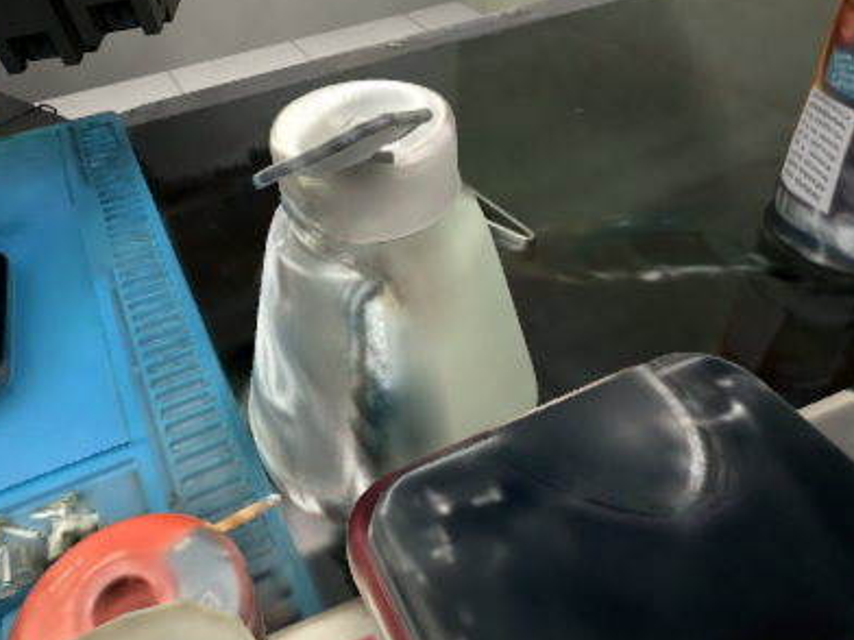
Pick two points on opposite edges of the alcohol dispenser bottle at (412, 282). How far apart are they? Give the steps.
Actual size ≈ 6.0 cm
Endpoints: (257, 331), (498, 256)
Size in the image = √((498 − 257)² + (331 − 256)²) = 252 px
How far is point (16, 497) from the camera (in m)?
0.19
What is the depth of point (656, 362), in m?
0.13
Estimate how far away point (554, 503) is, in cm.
10.6
